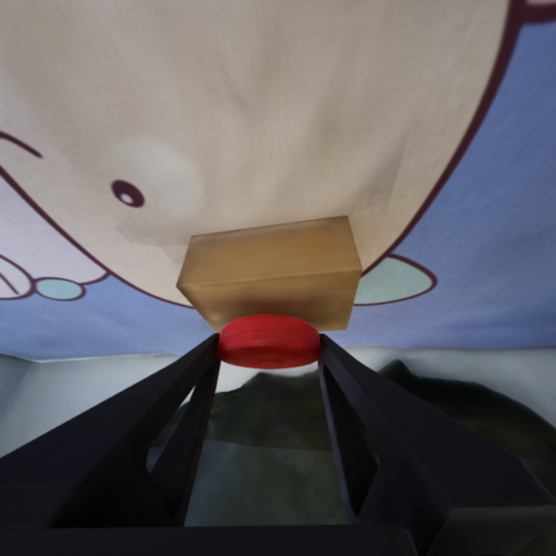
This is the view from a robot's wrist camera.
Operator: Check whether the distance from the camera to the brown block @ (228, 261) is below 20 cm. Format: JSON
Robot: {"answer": true}
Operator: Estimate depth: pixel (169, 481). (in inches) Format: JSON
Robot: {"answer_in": 2.8}
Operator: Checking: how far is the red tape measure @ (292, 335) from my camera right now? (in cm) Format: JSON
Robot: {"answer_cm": 8.8}
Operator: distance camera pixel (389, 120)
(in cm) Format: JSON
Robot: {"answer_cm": 7.6}
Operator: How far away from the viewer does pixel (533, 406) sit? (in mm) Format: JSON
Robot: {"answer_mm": 182}
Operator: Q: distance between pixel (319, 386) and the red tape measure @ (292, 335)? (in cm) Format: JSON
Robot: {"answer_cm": 14.0}
